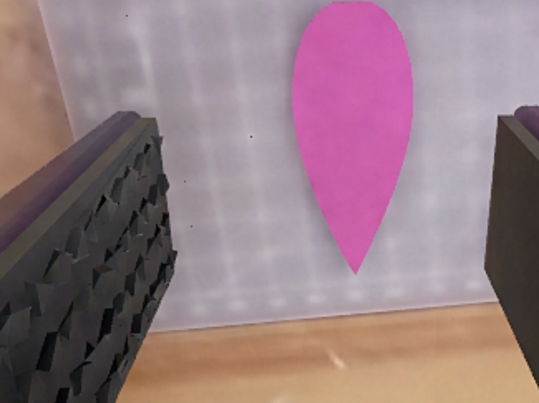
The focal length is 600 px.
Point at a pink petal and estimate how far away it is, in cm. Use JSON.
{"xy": [365, 47], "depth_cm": 12.8}
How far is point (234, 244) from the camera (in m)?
0.148
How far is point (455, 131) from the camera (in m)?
0.137
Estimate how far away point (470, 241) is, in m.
0.147
